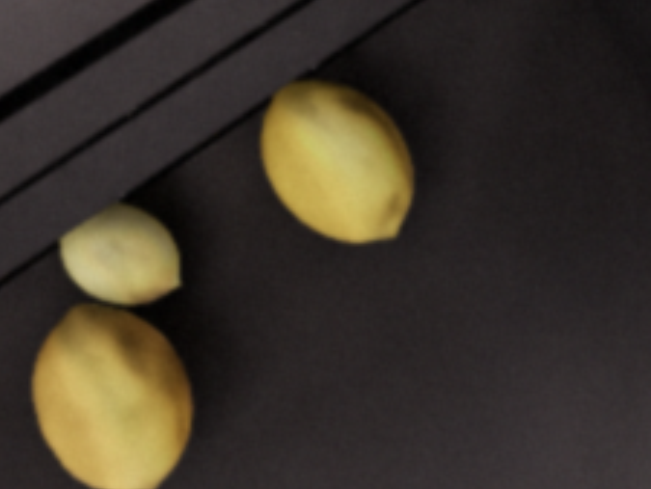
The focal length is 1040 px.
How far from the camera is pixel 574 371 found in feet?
1.967

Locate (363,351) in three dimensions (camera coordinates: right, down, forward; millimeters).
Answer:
(21, 56, 561)

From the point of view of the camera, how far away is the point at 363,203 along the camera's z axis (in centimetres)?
48.9

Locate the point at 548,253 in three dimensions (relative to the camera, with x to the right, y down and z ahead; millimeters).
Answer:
(127, 5, 587)

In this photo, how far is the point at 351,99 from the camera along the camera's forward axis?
1.610ft

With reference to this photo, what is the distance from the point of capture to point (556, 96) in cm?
57.9

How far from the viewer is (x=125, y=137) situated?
1.468 feet

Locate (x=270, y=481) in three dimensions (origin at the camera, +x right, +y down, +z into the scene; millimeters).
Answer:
(-27, 120, 554)

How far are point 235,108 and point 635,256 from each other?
0.894 ft

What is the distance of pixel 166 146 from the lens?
45.3 centimetres

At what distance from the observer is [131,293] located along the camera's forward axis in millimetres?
486

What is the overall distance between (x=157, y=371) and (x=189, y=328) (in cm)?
6.0

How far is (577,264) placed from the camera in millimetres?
593

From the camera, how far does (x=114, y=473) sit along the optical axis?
473 millimetres
